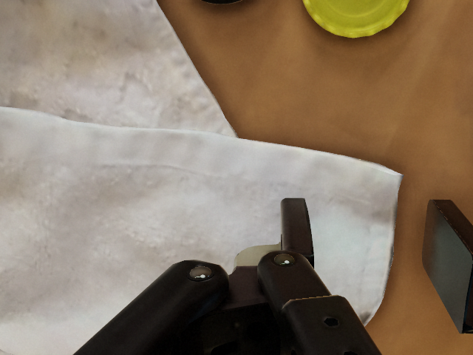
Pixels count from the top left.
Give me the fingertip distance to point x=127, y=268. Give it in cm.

It measures 8.1 centimetres.

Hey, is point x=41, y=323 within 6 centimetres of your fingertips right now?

Nope

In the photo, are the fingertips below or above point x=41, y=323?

In the photo, the fingertips are above point x=41, y=323.

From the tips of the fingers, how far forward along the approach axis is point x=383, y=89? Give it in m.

Something like 0.014 metres.

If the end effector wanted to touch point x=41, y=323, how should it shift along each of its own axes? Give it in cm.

You'd move 11.0 centimetres to the left, 4.8 centimetres down and 1.2 centimetres forward.

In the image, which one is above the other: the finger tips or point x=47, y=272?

In the image, the finger tips are above point x=47, y=272.

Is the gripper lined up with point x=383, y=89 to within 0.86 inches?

Nope

